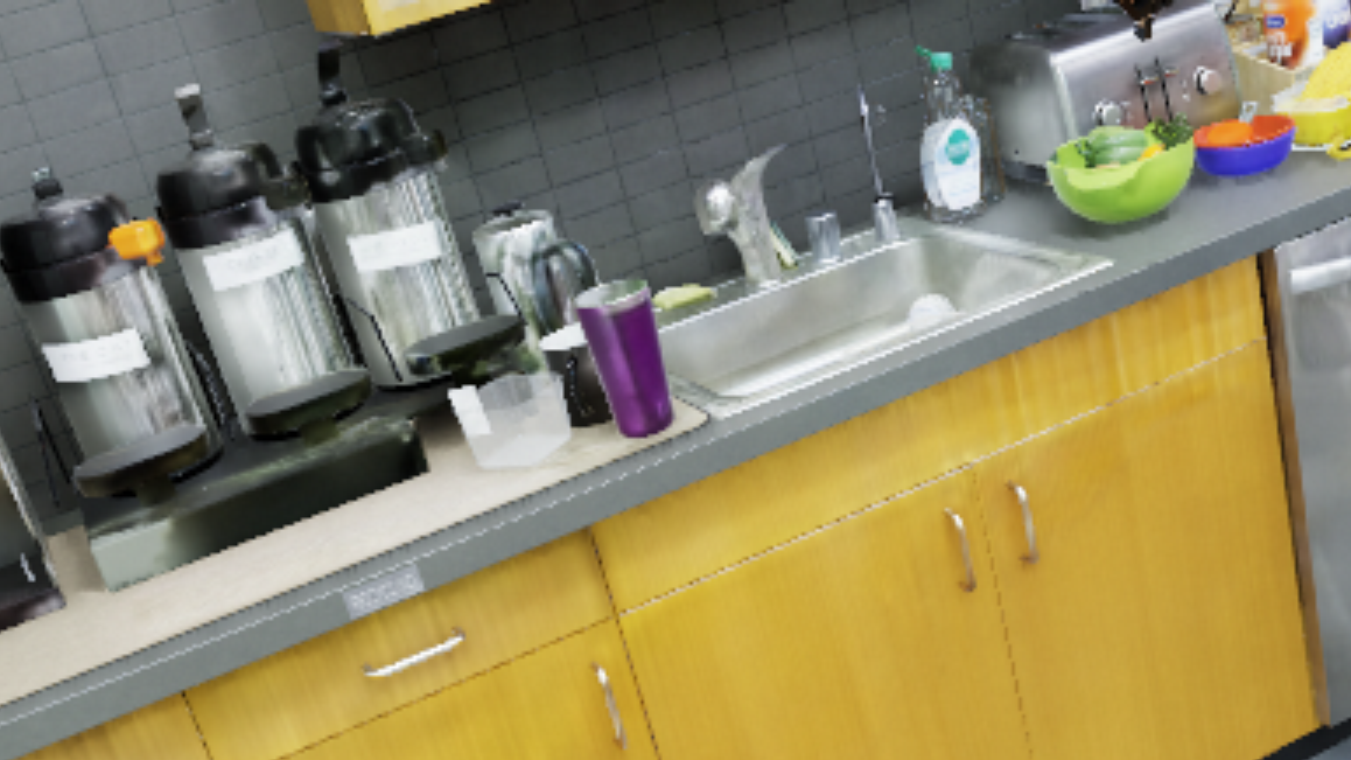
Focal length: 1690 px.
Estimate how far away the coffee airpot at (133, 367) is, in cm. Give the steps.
Physical size ≈ 38.1 cm
Endpoints: (45, 168), (185, 482)
Apparent size = √((185 - 45)² + (482 - 168)²) = 344 px
Depth = focal length × physical size / apparent size = 1690 × 38.1 / 344 = 187.2 cm
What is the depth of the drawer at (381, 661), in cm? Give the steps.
Physical size ≈ 43.7 cm
Endpoints: (203, 736), (601, 570)
Apparent size = √((601 - 203)² + (736 - 570)²) = 431 px
Depth = focal length × physical size / apparent size = 1690 × 43.7 / 431 = 171.4 cm
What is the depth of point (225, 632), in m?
1.644
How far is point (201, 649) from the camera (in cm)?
163.1
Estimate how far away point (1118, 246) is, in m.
2.097
